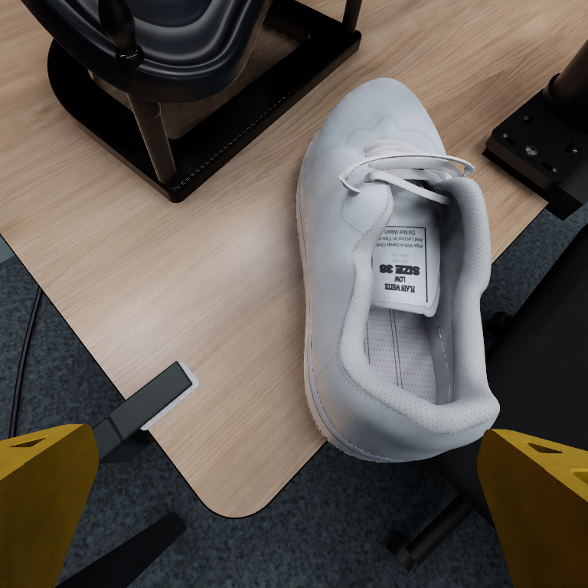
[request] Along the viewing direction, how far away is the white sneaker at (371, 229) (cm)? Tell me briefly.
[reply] The camera is separated from the white sneaker at (371, 229) by 16.3 cm.
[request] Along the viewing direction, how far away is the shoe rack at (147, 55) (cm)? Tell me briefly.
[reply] The camera is separated from the shoe rack at (147, 55) by 20.0 cm.
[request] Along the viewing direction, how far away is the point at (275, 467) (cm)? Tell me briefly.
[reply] The camera is separated from the point at (275, 467) by 21.1 cm.
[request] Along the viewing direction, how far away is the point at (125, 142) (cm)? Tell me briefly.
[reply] The camera is separated from the point at (125, 142) by 28.4 cm.
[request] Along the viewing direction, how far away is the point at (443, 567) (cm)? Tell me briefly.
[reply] The camera is separated from the point at (443, 567) by 69.8 cm.
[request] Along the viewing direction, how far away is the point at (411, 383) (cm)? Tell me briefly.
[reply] The camera is separated from the point at (411, 383) by 21.0 cm.
